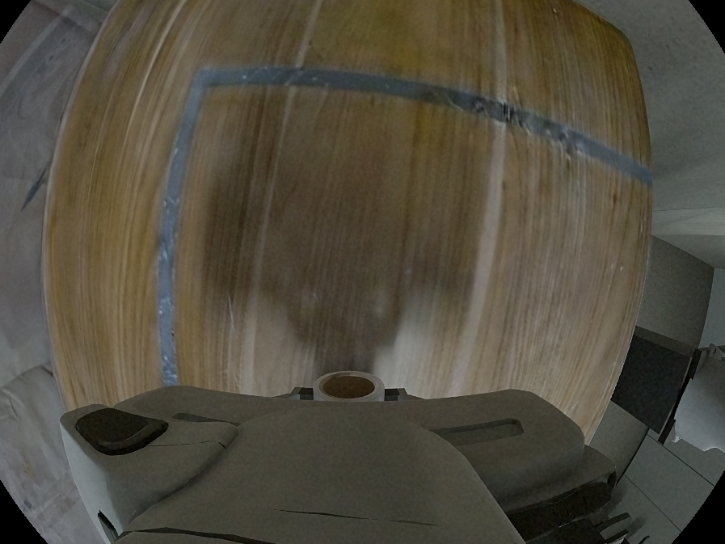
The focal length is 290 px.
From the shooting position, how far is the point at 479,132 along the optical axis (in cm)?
19.8

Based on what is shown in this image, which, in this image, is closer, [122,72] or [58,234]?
[122,72]

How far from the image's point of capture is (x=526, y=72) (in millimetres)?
190

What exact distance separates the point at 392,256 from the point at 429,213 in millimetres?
42

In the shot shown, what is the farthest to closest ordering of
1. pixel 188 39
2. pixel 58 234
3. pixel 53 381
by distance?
pixel 53 381 → pixel 58 234 → pixel 188 39

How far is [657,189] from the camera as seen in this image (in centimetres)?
56.5

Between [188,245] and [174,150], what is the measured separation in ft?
0.28

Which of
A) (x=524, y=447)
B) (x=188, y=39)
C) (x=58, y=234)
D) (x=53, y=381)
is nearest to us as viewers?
(x=524, y=447)

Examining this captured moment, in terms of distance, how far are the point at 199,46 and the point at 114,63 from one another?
13.7cm

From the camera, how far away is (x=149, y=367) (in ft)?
0.73

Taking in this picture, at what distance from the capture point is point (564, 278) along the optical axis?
0.21 meters

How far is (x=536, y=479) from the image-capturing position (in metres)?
0.07

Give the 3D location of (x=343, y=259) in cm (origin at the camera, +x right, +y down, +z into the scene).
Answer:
(-1.4, -0.9, 21.0)

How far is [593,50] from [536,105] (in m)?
0.15

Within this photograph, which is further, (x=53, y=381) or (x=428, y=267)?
(x=53, y=381)

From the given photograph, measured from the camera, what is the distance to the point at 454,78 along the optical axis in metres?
0.19

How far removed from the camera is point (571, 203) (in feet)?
0.67

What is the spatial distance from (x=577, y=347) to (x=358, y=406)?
22.9cm

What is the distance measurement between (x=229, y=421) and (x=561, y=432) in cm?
12.9

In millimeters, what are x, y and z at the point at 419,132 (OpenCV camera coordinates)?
(43, -106, 199)

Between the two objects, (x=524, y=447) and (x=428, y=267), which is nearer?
(x=524, y=447)

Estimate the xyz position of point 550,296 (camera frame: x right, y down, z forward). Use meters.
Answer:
(0.162, 0.022, 0.214)

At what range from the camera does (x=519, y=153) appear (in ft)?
0.66
